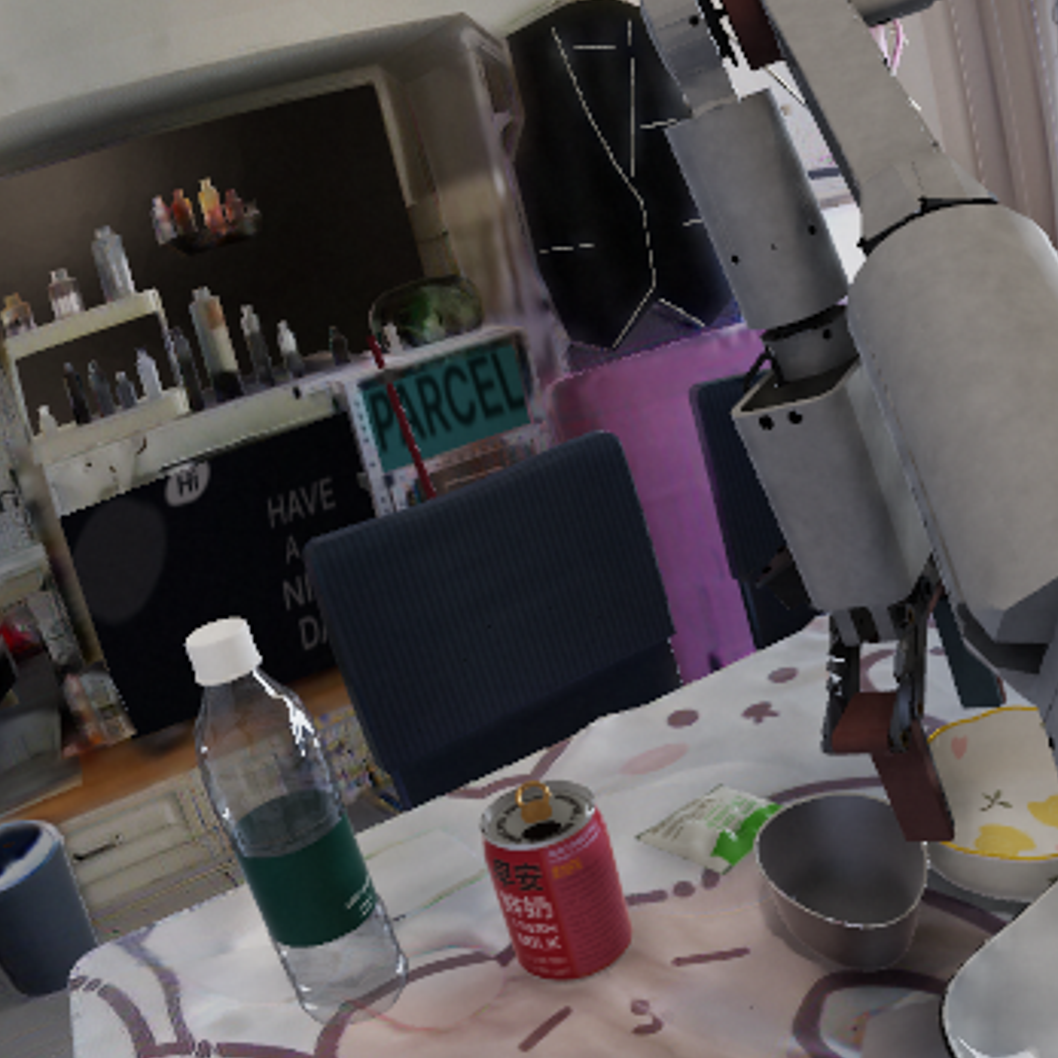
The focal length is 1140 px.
Q1. How long is the red drink can located at (565, 907) in reality? Give it in centimeters. Tell me briefly.
A1. Best guess, 10.8 cm.

Q2. Before the grasp: does the red drink can located at (565, 907) fit within a 10 cm grip aperture?
A2. yes

Q3. Please identify which of the clear green-labelled bottle located at (257, 748) and the green white sachet located at (708, 827) is nearest the camera. Tell me briefly.
A3. Pretty sure it's the clear green-labelled bottle.

Q4. Calculate the distance from the clear green-labelled bottle located at (257, 748) to the green white sachet located at (708, 827). Give it in centimeters. Tell me briefly.
A4. Approximately 28.0 cm.

